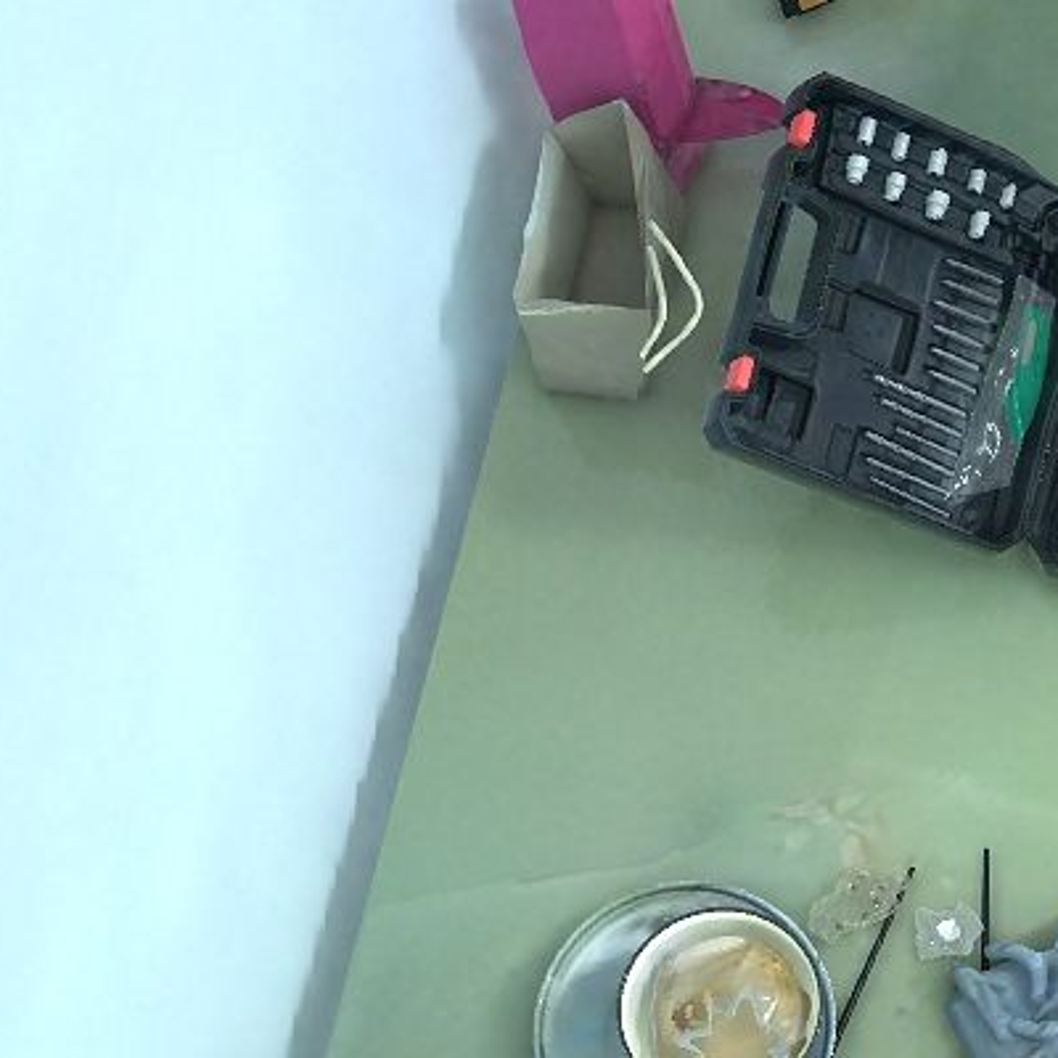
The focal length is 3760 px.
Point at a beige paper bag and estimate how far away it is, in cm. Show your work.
Pixel: (569, 294)
Endpoints: (580, 111), (622, 396)
Apparent size = √((622 - 580)² + (396 - 111)²) = 288 px
Actual size ≈ 21.7 cm
Depth = focal length · actual size / apparent size = 3760 · 21.7 / 288 = 283.3 cm
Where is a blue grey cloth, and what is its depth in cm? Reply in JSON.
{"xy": [1022, 995], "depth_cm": 254.1}
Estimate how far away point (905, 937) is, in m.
2.60
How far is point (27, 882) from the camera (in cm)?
220.1
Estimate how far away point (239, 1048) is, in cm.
260.8
